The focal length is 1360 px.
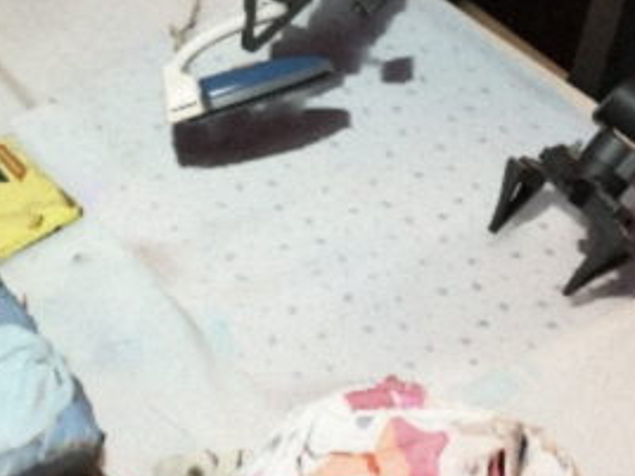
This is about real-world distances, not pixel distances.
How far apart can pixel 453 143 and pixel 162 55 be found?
13.79 inches

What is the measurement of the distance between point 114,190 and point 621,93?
0.517 m

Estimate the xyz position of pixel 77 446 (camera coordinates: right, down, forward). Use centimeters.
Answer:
(-20.5, 17.8, 114.8)

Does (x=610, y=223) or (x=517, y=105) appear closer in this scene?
(x=610, y=223)

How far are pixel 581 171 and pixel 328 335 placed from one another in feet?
0.928

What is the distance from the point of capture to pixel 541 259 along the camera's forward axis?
139.2 cm

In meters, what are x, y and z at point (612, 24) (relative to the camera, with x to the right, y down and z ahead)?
(0.365, -0.265, 1.718)

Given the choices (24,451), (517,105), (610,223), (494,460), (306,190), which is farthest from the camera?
(517,105)

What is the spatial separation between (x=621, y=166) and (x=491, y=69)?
31.7cm

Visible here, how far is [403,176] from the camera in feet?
4.781

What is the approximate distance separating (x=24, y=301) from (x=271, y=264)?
9.80 inches

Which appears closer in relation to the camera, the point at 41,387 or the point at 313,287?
the point at 41,387

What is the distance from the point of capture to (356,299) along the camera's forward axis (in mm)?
1339

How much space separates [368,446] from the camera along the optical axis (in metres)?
1.044

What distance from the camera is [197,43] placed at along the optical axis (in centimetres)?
136.9

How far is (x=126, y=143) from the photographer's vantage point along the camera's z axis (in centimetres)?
146.1

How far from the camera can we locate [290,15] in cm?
136.0

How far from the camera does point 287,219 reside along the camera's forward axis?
1.404 metres

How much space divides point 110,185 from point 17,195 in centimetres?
9.8

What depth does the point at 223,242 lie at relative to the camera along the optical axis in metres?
1.375

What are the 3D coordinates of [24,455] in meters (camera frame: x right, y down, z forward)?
(-0.246, 0.183, 1.128)

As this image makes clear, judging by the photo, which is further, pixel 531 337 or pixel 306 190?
pixel 306 190

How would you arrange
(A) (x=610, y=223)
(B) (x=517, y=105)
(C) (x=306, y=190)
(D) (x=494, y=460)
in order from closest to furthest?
1. (D) (x=494, y=460)
2. (A) (x=610, y=223)
3. (C) (x=306, y=190)
4. (B) (x=517, y=105)
